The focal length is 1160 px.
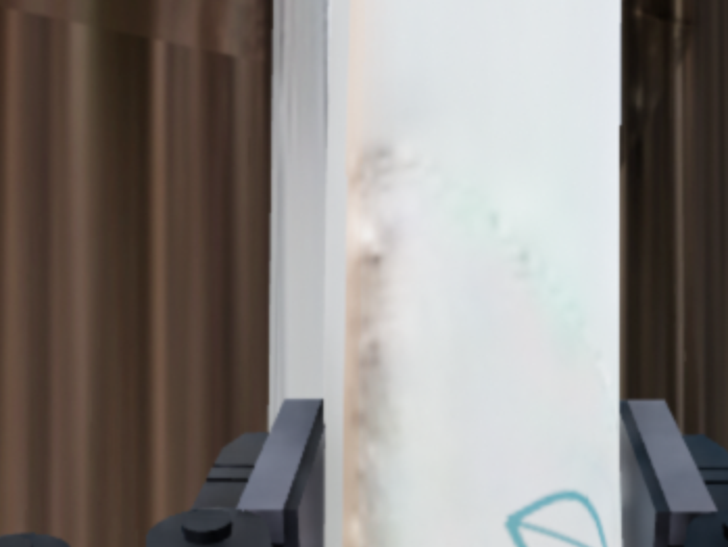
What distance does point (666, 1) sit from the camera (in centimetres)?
132.6

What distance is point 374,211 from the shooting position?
0.453ft

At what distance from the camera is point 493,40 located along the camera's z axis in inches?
5.32

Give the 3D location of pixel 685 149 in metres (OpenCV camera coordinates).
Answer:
(0.364, -0.139, 1.307)

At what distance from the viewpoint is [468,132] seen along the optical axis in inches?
5.28

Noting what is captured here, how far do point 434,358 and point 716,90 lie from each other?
4.152ft

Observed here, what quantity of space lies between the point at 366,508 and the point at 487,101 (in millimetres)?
49

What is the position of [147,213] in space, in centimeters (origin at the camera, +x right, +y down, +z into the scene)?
(-13.1, -3.5, 73.0)

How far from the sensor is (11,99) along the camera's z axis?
724 mm

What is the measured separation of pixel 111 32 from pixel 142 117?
0.178 ft

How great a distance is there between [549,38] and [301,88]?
0.602 metres

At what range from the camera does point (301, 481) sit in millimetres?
130

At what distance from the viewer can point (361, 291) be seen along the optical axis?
0.454ft

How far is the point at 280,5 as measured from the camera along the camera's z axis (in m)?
0.739

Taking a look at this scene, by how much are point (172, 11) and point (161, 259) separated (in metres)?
0.154

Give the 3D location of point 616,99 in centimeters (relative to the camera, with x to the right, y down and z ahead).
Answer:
(3.2, -2.2, 14.6)

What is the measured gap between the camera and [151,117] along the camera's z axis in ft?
2.421
